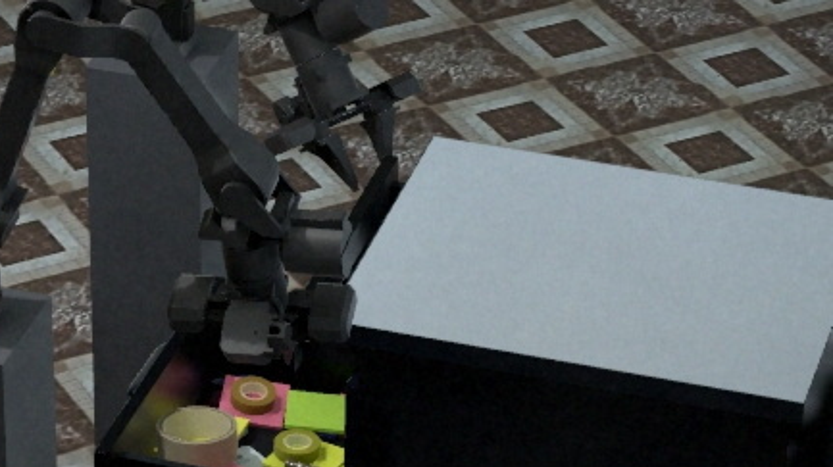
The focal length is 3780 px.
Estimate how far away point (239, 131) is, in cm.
371.5
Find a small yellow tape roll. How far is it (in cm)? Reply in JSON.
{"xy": [314, 448], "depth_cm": 425.9}
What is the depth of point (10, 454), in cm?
390.1
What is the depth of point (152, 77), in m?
3.669
